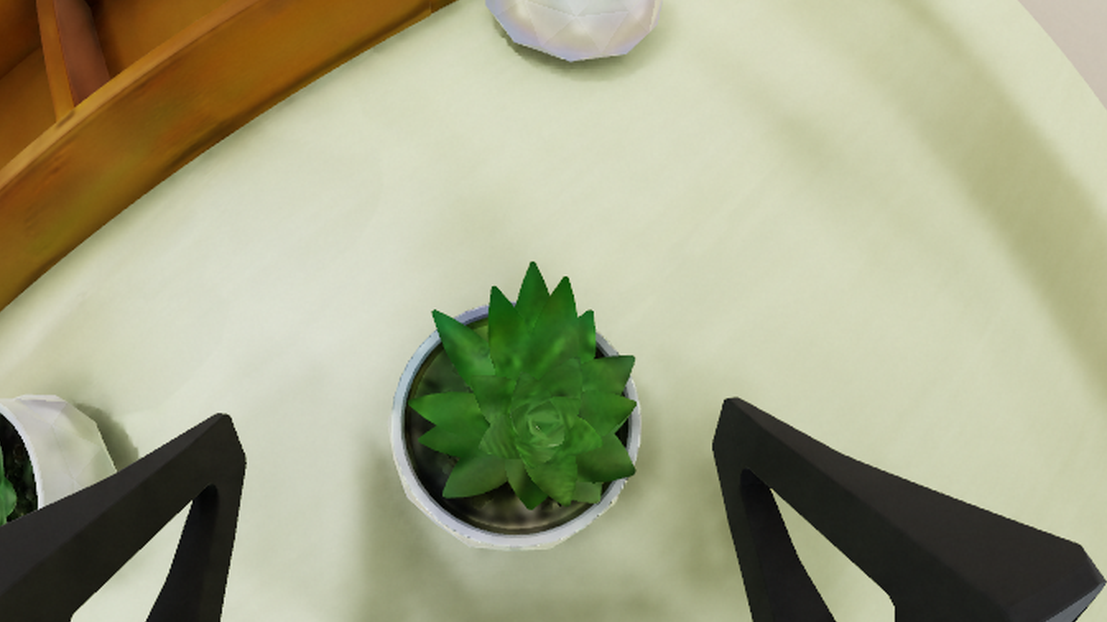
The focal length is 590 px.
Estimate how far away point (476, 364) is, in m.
0.123
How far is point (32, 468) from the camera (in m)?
0.121
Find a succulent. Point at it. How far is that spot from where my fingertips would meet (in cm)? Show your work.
Where the fingertips would meet: at (476, 439), depth ≈ 11.0 cm
Succulent: at (507, 392), depth ≈ 11.7 cm
Forward = object depth − fingertip depth = 11.7 − 11.0 = 0.7 cm
Right of the fingertips ≈ 0.6 cm
Down from the fingertips ≈ -0.8 cm
Total distance = √(forward² + right² + down²) = √(0.7² + 0.6² + (-0.8)²) = 1.2 cm
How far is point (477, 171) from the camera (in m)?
0.193
